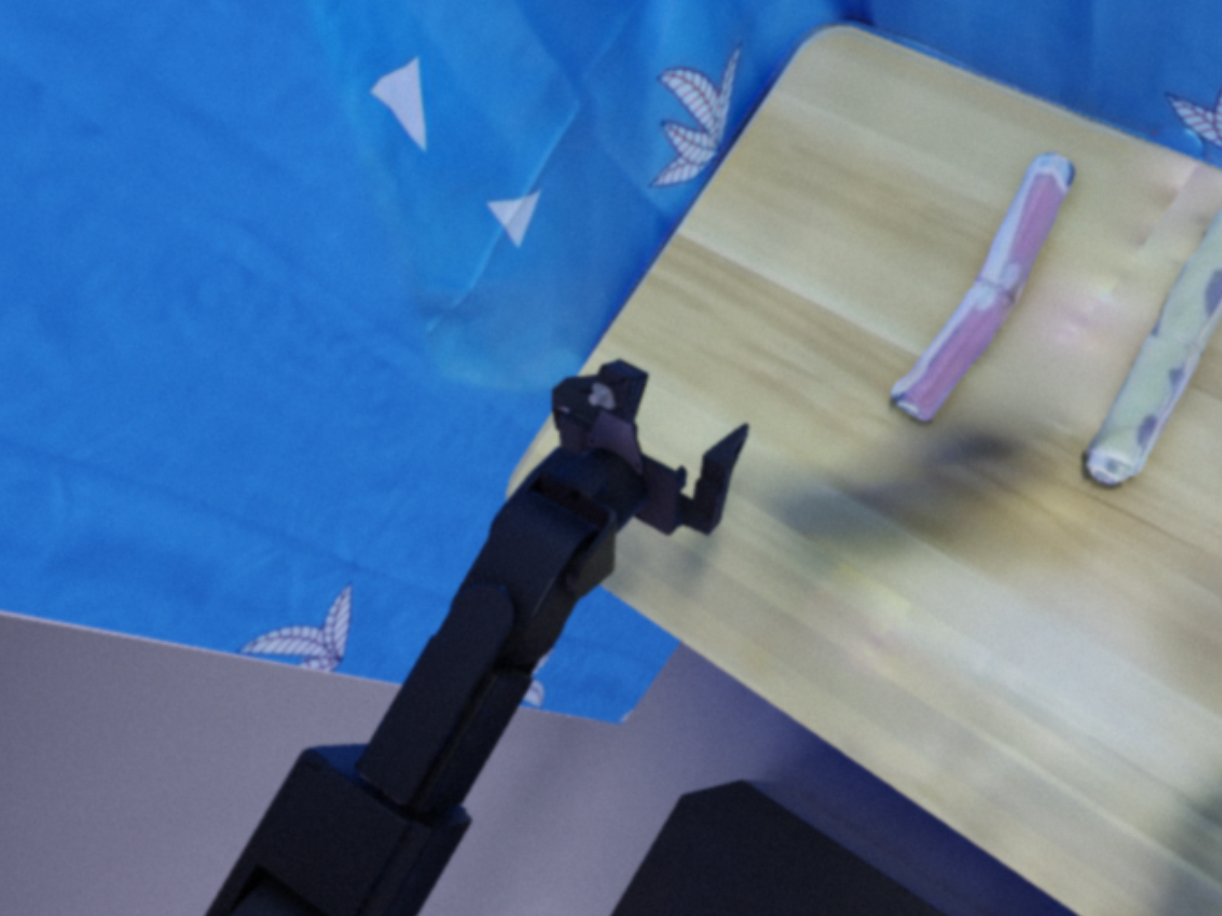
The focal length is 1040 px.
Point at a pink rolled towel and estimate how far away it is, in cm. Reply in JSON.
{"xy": [1049, 169], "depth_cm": 90.2}
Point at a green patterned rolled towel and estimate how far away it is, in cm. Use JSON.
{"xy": [1119, 446], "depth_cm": 82.7}
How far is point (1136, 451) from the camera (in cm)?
82.9
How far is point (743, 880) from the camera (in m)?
1.354
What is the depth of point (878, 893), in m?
1.302
